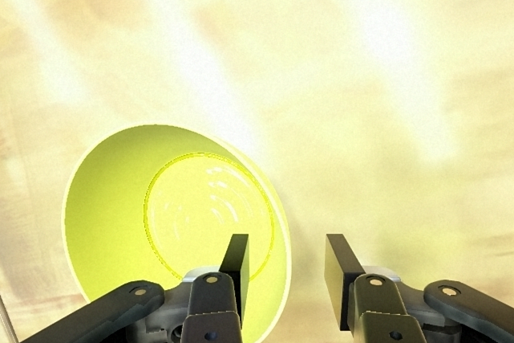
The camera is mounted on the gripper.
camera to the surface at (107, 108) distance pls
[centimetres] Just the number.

19.1

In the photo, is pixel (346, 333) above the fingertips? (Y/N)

N

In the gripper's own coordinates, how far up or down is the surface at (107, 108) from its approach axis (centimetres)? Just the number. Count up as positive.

6.6

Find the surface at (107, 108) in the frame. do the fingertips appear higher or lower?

lower

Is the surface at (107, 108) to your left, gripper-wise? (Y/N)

Y

